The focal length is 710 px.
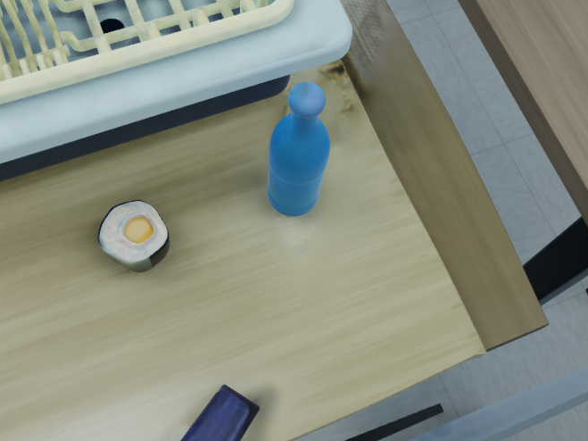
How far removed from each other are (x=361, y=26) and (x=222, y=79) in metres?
0.17

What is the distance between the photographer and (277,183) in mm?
377

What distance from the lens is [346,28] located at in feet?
1.20

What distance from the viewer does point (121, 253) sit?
369 millimetres

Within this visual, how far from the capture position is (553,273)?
1.989 feet

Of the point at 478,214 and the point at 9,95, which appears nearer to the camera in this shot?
the point at 9,95

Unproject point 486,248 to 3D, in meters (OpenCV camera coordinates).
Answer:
(0.117, 0.017, 0.428)

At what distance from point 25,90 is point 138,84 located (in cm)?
5.2

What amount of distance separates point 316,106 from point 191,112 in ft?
0.40

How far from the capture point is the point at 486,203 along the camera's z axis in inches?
17.28

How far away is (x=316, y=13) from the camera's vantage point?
367mm

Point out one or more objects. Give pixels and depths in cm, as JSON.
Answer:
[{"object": "yellow dish rack", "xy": [9, 84], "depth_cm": 33.1}, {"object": "light blue sink", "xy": [53, 136], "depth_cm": 33.5}, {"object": "blue bottle", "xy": [308, 161], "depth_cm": 34.8}]

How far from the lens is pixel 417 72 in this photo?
0.47 meters

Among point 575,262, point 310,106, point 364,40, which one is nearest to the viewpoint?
point 310,106

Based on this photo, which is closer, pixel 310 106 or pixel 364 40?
pixel 310 106

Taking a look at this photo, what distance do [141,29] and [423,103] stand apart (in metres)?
0.18

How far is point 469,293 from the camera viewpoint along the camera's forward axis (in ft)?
1.37

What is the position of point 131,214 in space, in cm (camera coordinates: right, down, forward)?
(-8.5, -0.3, 37.3)
